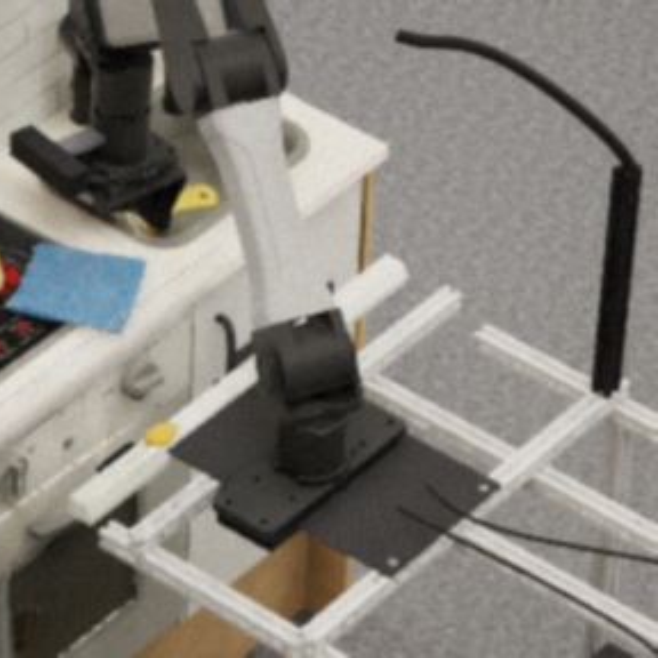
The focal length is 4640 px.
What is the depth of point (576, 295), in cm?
537.9
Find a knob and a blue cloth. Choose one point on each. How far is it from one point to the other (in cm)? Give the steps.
Knob: pixel (135, 371), depth ≈ 434.6 cm
Blue cloth: pixel (49, 295), depth ≈ 434.4 cm
Offset in the image plane ≈ 10.8 cm
Depth offset = 434.6 - 434.4 = 0.2 cm
Distance = √(offset in the image plane² + depth offset²) = √(10.8² + 0.2²) = 10.8 cm
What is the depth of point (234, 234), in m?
4.43
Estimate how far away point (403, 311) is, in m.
5.36
